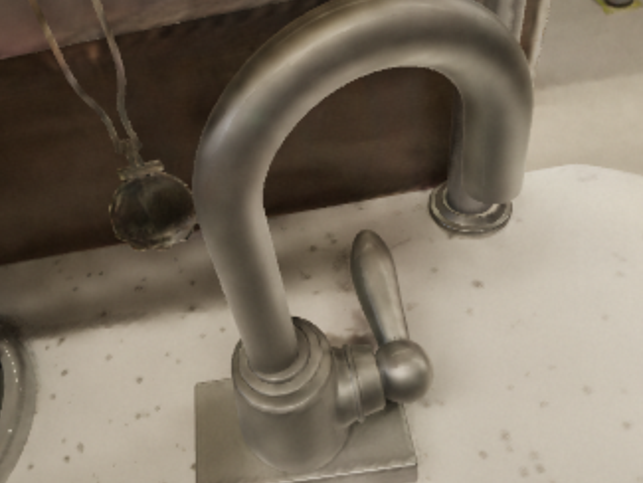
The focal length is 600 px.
Between the tap spout seen at (335, 42) and the spot at (434, 478), the one more in the foreground is the tap spout seen at (335, 42).
In this image, the depth of the faucet seen at (329, 444) is roughly twenty-four centimetres.
Comparing the spot at (551, 97) with the hanging ladle seen at (139, 214), the nearer to the camera is the hanging ladle seen at (139, 214).
Judging by eye, the tap lever seen at (396, 377) is twenty-three centimetres from the camera.
The estimated depth of the spot at (101, 329) from the camera is thirty-two centimetres.
In camera coordinates, the spot at (232, 68) has a depth of twenty-eight centimetres.
The Euclidean distance from the tap lever seen at (396, 377) to the hanging ladle seen at (139, 214) measures thirteen centimetres.
From the viewpoint of this photo, the spot at (72, 349) is thirty-one centimetres away.
